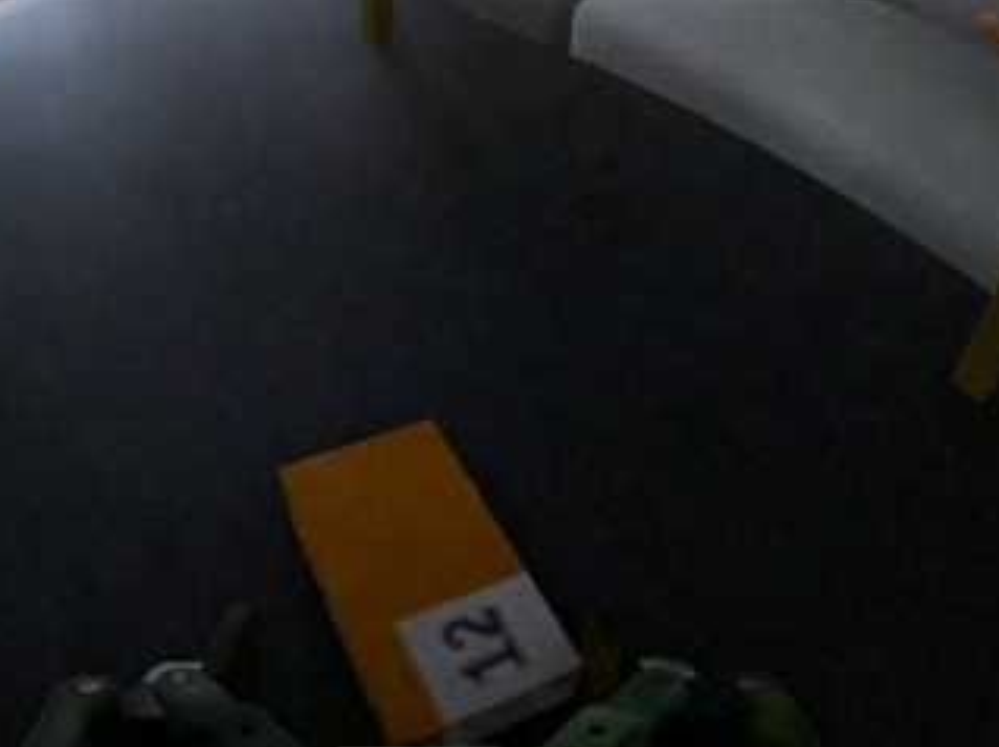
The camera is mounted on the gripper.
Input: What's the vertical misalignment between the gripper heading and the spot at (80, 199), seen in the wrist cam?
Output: 5.4 in up
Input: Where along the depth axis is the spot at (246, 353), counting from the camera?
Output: 11.9 in
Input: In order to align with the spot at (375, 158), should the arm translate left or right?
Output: left
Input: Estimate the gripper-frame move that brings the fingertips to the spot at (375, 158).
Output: 1.0 in left, 6.1 in up, 10.0 in forward
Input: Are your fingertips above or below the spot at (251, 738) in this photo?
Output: above
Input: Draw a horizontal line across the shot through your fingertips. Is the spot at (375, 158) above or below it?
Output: above
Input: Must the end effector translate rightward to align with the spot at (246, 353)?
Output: no
